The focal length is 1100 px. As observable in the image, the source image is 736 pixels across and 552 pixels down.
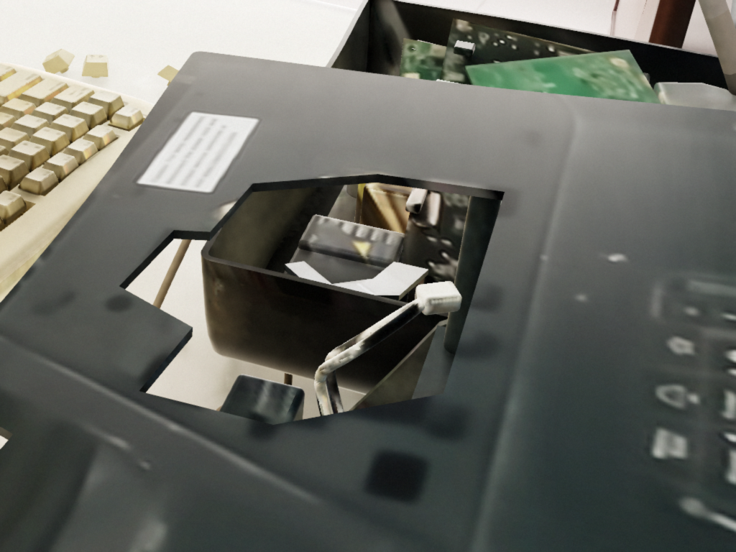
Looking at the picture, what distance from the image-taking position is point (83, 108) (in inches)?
25.51

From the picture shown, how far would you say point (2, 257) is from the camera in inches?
20.91

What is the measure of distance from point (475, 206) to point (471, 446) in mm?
122

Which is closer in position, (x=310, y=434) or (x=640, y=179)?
(x=310, y=434)

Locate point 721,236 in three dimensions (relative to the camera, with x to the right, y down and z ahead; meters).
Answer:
(0.097, -0.011, 0.303)

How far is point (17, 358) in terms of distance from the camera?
0.27 metres

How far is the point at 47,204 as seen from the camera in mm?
573

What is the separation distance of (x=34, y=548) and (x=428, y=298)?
0.14 m

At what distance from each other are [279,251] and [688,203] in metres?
0.30

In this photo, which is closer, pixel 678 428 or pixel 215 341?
pixel 678 428

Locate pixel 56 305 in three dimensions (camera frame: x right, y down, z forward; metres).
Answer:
(-0.080, 0.008, 0.282)

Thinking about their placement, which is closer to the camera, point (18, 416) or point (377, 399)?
point (18, 416)

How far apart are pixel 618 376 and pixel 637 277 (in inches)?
1.56

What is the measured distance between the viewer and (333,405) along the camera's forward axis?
33.3 centimetres

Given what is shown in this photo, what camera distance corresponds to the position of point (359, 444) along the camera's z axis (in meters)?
0.24

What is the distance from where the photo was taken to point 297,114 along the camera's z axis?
0.36m

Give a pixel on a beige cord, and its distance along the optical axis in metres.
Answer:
(174, 269), 0.460 metres

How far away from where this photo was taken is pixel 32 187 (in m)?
0.58
